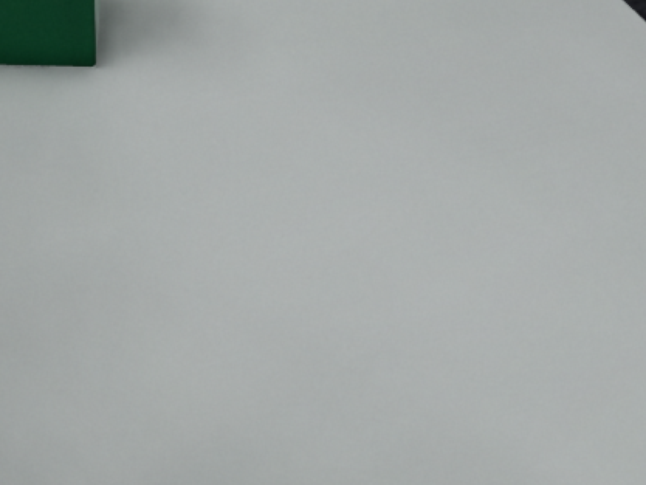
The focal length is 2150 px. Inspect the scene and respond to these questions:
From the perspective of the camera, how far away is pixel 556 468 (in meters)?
0.71

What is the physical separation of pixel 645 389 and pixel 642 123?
15.2cm

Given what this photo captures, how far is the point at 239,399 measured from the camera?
72.7cm

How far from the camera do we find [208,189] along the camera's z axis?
0.81 m

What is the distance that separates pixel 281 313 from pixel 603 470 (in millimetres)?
129

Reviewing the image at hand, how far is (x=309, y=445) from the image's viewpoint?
71.2 cm

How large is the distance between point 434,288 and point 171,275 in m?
0.09

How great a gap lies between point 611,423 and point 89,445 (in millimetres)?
175

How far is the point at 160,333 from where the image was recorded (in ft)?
2.46

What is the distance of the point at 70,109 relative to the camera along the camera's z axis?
0.84 metres

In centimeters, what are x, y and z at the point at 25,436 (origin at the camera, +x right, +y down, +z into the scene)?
(-9.7, 6.3, 70.9)

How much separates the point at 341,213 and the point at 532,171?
0.261 feet

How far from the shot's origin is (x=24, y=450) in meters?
0.70

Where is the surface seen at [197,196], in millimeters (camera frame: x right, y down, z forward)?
(-47, -17, 806)

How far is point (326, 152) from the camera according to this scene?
830mm

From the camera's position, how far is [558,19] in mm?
907

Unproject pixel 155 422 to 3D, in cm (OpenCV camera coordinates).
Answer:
(-5.5, 6.0, 71.6)

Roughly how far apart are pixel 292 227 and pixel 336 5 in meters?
0.15
